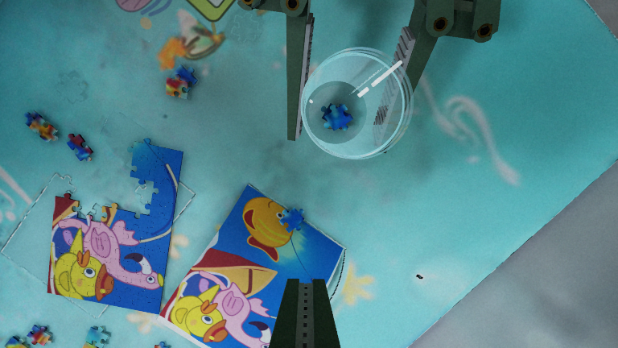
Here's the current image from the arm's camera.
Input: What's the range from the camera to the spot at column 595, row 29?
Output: around 0.235 meters
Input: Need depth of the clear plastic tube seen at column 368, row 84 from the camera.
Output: around 0.191 meters
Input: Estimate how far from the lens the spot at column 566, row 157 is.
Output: around 0.252 meters
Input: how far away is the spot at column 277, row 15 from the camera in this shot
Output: around 0.234 meters
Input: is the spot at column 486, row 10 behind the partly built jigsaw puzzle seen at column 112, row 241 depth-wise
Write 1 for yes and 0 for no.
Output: 0
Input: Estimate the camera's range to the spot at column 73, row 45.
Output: around 0.238 meters
